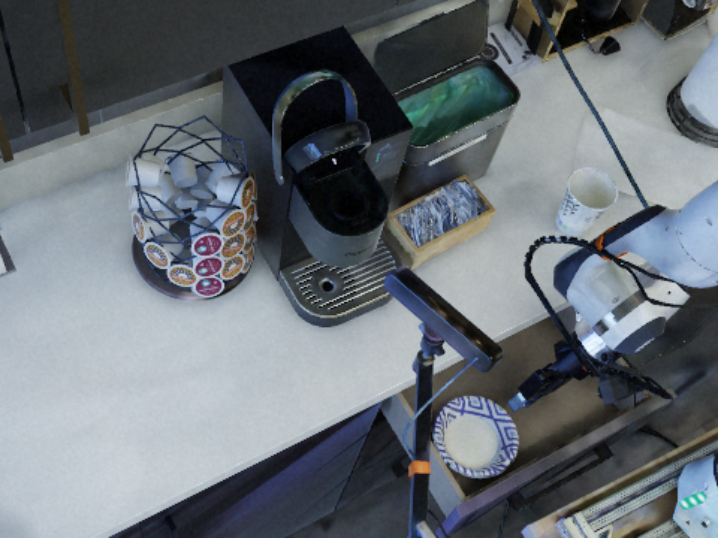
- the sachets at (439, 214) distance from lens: 5.6 ft
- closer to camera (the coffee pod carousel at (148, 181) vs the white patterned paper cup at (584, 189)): the coffee pod carousel
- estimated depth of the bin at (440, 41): 5.4 ft
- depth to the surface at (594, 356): 5.3 ft
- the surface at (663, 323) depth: 5.0 ft
